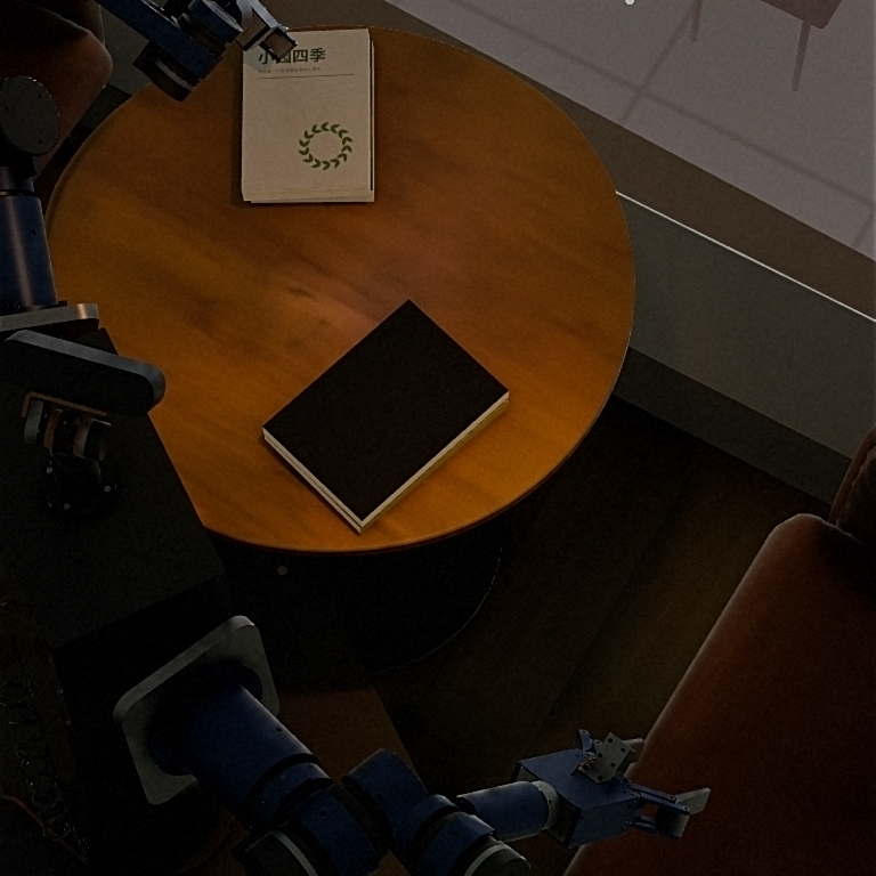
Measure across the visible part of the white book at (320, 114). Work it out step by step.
Real span ≈ 15.2 cm
Edges: (242, 114), (370, 114)
Apparent span = 370 − 242 = 128 px
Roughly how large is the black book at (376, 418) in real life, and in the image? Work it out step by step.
Real span ≈ 23.9 cm
Edges: (310, 478), (460, 345)
Apparent span = √((460 − 310)² + (478 − 345)²) = 200 px
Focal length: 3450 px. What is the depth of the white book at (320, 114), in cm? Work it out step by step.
Depth = focal length × real span ÷ apparent span = 3450 × 15.2 ÷ 128 = 409.7 cm
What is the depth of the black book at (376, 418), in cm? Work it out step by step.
Depth = focal length × real span ÷ apparent span = 3450 × 23.9 ÷ 200 = 412.3 cm
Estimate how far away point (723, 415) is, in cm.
469.3
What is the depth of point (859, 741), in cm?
416.8
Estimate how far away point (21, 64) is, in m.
4.57
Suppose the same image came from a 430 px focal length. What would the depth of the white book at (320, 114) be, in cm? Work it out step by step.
Depth = focal length × real span ÷ apparent span = 430 × 15.2 ÷ 128 = 51.1 cm
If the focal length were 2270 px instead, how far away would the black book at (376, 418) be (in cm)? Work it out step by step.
Depth = focal length × real span ÷ apparent span = 2270 × 23.9 ÷ 200 = 271.3 cm
